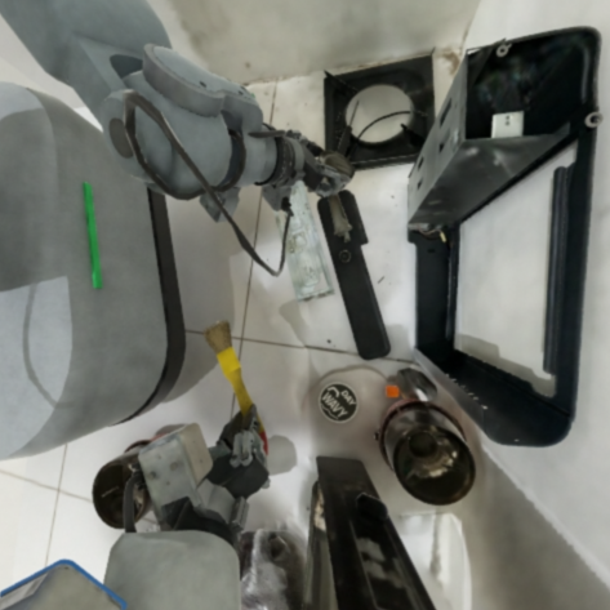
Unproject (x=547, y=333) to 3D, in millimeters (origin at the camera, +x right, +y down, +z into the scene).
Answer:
(210, 23, 216)

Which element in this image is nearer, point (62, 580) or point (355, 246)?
point (62, 580)

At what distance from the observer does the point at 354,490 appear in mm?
380

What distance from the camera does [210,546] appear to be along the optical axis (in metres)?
0.17

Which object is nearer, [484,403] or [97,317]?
[484,403]

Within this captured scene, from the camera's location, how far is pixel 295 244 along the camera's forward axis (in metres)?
0.53

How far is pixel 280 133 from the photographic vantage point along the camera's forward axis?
0.905 feet

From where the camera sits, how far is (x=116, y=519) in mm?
453

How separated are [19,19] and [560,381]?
0.51 metres

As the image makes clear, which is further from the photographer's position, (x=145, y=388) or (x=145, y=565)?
(x=145, y=388)

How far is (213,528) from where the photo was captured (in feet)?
0.61

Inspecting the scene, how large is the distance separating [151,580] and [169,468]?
0.06 m

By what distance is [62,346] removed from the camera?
0.31 meters

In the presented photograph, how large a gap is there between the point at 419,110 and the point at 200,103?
0.49 metres

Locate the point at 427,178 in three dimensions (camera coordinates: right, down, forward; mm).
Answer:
(158, -165, 319)

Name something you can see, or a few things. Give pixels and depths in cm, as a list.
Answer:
- yellow brush [225,348]: 36.2 cm
- black long cover panel [372,339]: 47.7 cm
- dark open cylinder [432,439]: 38.4 cm

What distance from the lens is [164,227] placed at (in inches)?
19.91

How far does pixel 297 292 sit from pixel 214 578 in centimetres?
41.1
